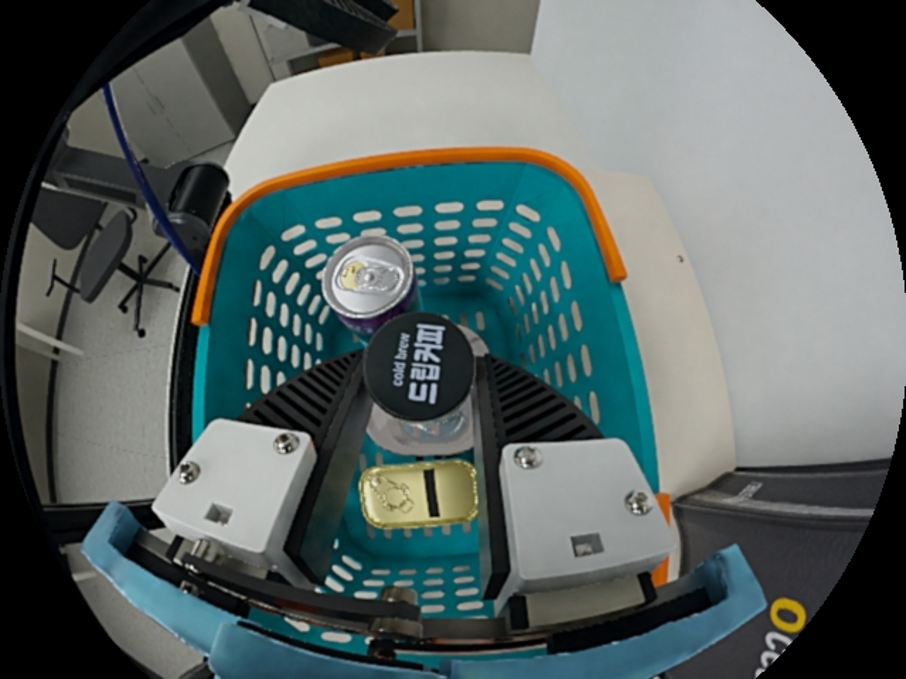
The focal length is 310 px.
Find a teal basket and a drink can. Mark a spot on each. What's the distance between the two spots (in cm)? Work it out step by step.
Teal basket: at (579, 217), depth ≈ 18.6 cm
Drink can: at (350, 280), depth ≈ 17.5 cm
Gap in the image plane ≈ 15.2 cm
Depth gap = 18.6 − 17.5 = 1.1 cm
Total distance = √(gap in the image plane² + depth gap²) = √(15.2² + 1.1²) = 15.2 cm
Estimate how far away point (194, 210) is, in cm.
23.4
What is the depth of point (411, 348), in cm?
10.6
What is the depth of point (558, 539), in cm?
4.7
